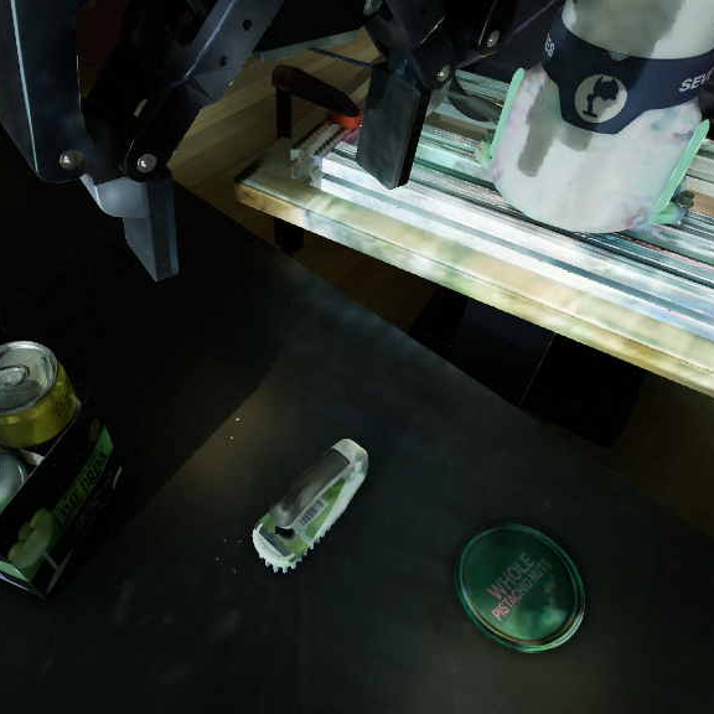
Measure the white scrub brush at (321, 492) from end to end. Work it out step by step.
Real span ≈ 10.0 cm
Edge pixels: (264, 557), (362, 448)
Span in pixels = √((362 - 264)² + (557 - 448)²) = 147 px
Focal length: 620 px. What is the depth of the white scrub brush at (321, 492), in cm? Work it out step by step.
Distance = focal length · real span / span in pixels = 620 · 10.0 / 147 = 42.2 cm
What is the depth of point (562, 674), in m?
0.401
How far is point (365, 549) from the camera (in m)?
0.454
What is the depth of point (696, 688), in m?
0.395
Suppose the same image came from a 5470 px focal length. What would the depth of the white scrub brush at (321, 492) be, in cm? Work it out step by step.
Distance = focal length · real span / span in pixels = 5470 · 10.0 / 147 = 372.1 cm
